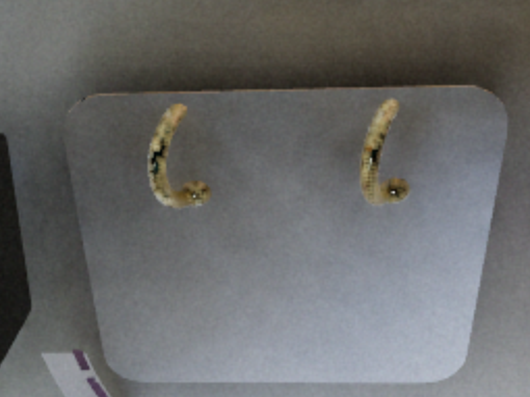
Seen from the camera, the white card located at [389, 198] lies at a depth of 0.081 m.
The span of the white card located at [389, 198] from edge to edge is 0.050 m.
